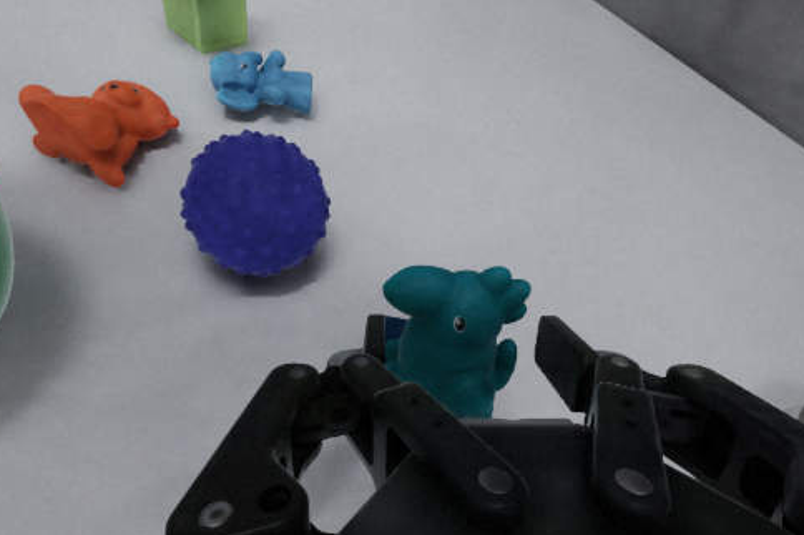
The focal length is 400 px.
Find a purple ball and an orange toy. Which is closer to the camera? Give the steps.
Purple ball: at (243, 213), depth ≈ 20.5 cm
Orange toy: at (100, 142), depth ≈ 24.4 cm
Comparison: 20.5 < 24.4
Answer: purple ball
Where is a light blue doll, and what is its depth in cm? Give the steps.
Pixel: (248, 87)
Opposite edges: (210, 78), (312, 83)
Size in the image = √((312 - 210)² + (83 - 78)²) = 102 px
Physical size ≈ 8.3 cm
Depth = focal length · physical size / size in the image = 400 · 8.3 / 102 = 32.5 cm
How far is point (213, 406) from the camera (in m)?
0.21
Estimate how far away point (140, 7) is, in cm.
39.6
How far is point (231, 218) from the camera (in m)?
0.20
